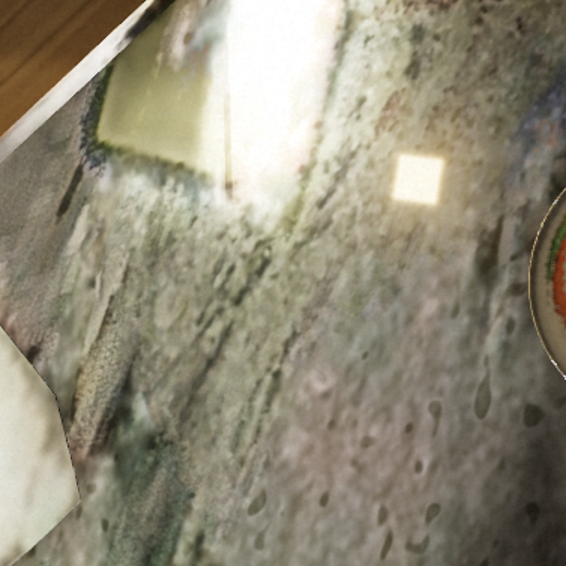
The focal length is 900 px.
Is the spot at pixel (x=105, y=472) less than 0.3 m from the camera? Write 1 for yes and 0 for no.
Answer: 0
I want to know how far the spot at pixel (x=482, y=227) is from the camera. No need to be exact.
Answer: 0.45 m.
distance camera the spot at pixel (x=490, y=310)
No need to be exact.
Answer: 0.45 m.
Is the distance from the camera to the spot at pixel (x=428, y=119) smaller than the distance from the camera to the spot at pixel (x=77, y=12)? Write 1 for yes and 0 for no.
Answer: 1
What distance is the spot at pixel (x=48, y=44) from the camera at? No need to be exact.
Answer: 1.68 m.
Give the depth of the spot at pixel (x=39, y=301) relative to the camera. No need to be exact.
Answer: 0.55 m.
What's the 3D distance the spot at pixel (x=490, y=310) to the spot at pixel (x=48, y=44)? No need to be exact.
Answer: 1.41 m.
